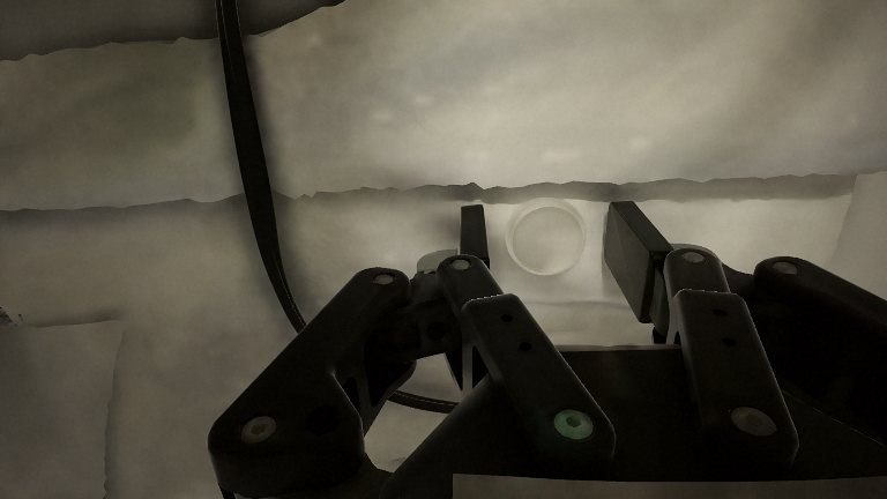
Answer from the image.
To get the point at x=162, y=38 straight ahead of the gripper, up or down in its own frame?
Up
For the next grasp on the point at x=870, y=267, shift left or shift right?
Right
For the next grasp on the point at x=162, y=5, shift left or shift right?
Left
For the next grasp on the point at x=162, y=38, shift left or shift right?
Left
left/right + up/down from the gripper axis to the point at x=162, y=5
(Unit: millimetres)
Left by 112 millimetres, up by 67 millimetres
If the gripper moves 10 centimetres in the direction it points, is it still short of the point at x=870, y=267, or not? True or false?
False
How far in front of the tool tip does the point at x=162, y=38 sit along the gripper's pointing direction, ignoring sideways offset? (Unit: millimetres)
6 millimetres
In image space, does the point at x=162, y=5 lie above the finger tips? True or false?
True
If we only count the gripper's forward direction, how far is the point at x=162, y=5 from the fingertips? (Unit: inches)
0.2 inches
